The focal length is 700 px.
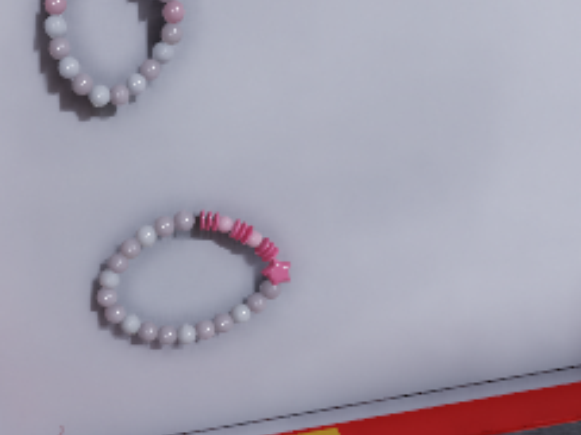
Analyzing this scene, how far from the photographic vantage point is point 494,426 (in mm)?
256

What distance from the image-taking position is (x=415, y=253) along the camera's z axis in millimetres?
261

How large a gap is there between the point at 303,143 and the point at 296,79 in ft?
0.068

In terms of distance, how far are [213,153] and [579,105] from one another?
0.388 feet

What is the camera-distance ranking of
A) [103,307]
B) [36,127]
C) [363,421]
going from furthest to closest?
[363,421]
[103,307]
[36,127]

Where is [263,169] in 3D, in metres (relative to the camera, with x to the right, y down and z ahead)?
(-0.010, -0.015, 0.239)

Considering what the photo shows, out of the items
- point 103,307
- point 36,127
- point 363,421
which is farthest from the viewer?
point 363,421

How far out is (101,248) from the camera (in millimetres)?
234

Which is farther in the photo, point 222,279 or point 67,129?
point 222,279

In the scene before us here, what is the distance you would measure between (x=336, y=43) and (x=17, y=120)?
10.4cm

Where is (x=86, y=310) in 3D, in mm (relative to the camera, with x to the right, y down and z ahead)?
(-72, 33, 239)

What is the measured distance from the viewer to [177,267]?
242mm

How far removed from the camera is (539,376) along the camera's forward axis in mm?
284

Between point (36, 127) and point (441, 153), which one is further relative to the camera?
point (441, 153)

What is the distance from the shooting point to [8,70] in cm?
21.1

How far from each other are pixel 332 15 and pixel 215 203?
68 millimetres

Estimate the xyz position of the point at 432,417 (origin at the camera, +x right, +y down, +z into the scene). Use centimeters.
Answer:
(4.9, 7.2, 26.3)

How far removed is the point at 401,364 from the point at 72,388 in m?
0.123

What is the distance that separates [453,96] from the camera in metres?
0.247

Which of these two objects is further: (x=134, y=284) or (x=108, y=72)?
(x=134, y=284)

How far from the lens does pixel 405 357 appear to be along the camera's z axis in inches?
10.72

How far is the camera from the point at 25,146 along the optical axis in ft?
0.717

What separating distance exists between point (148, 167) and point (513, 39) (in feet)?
0.393
